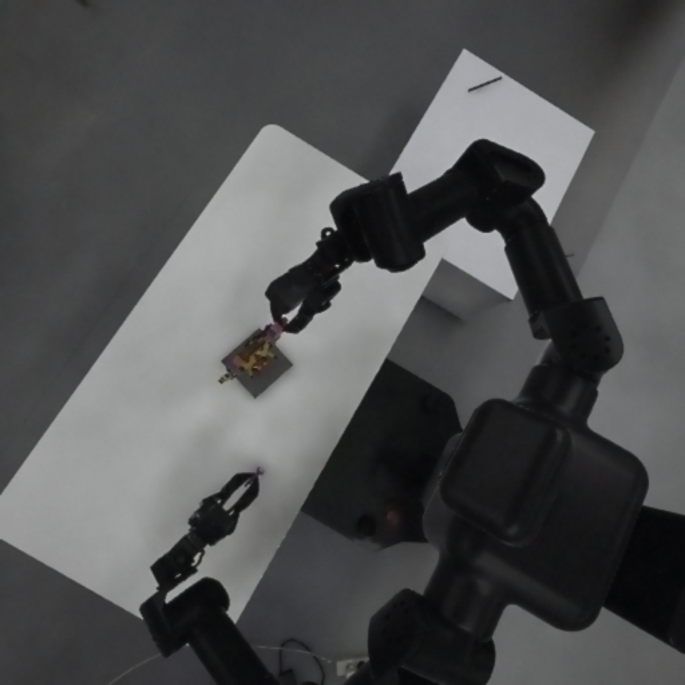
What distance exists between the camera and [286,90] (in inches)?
84.94

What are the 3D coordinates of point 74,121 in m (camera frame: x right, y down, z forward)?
(-1.156, -0.954, 2.008)

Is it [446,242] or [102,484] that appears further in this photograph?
[446,242]

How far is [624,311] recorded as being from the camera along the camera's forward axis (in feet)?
7.165

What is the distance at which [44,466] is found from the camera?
1056 millimetres

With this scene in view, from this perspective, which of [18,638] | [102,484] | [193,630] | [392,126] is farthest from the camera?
[392,126]

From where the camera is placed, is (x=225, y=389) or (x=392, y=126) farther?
(x=392, y=126)

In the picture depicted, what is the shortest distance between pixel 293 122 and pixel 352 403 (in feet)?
5.015

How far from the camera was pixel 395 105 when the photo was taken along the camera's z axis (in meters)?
2.215

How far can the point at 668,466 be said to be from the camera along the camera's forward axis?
6.833ft

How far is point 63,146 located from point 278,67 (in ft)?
3.329

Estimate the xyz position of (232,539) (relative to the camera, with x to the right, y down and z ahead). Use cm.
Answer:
(-25.7, 45.9, 108.4)

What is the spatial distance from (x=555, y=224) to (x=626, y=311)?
0.524m

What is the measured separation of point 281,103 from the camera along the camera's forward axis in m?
2.143

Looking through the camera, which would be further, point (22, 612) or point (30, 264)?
point (30, 264)

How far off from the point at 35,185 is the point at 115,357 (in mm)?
1307

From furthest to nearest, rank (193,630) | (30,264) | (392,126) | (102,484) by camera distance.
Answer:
(392,126), (30,264), (102,484), (193,630)

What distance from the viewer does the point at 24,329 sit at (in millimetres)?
1843

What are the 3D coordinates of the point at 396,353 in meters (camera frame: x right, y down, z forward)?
(0.234, 0.049, 2.014)

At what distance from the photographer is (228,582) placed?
42.08 inches

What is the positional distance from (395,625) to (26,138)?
7.591 ft

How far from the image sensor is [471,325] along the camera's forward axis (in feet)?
6.817

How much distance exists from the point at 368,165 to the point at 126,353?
147.4 cm
